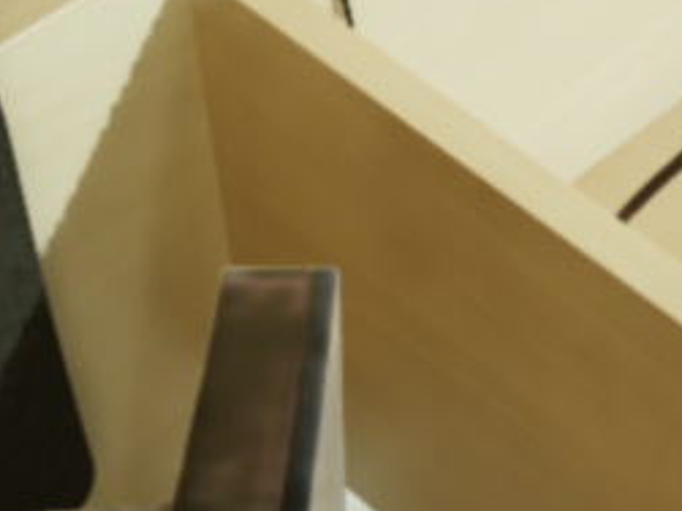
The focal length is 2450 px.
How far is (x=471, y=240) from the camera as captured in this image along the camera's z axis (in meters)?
0.723

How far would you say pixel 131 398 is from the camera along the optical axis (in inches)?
34.61

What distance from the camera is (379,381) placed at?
2.730 feet

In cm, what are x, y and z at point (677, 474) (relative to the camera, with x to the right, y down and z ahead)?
(9.7, 6.3, 70.3)

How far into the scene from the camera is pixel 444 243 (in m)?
0.738

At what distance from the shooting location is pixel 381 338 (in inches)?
31.93

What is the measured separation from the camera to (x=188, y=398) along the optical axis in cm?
90.3

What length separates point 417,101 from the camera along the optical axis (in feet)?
2.363

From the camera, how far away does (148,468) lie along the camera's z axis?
91.0 cm

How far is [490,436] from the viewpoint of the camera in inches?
30.99
